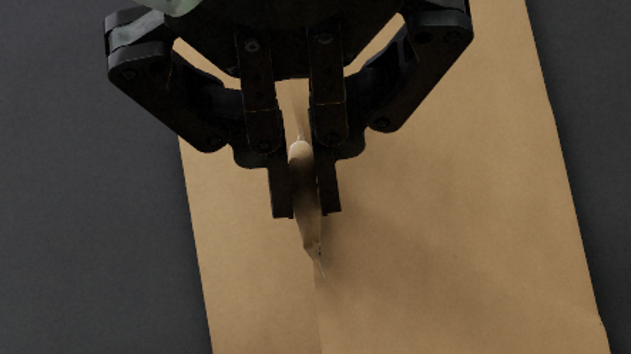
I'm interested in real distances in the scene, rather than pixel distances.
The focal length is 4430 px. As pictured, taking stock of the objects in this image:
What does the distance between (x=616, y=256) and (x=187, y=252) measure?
0.167 meters

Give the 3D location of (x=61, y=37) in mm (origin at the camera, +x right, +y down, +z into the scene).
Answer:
(-104, -57, 1807)

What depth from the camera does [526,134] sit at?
1729 mm

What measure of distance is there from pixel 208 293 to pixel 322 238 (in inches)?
4.34

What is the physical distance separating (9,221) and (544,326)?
22.8 centimetres

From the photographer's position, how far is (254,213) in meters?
1.733

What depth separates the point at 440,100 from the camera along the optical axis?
1.697m

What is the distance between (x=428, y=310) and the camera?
5.296 feet

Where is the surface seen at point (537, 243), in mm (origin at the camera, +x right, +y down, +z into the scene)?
(85, 25, 1686)

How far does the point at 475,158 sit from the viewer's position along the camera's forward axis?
1.690 m

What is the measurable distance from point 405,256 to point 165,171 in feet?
0.537

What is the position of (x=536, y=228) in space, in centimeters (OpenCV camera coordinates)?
(8.4, 2.0, 169.2)

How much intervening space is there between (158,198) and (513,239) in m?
0.155

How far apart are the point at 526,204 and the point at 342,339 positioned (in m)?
0.150

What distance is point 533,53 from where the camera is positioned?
1.776 meters

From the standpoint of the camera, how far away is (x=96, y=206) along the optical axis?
174.6cm

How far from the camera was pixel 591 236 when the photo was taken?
1722 millimetres

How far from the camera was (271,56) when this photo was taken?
153.8 cm
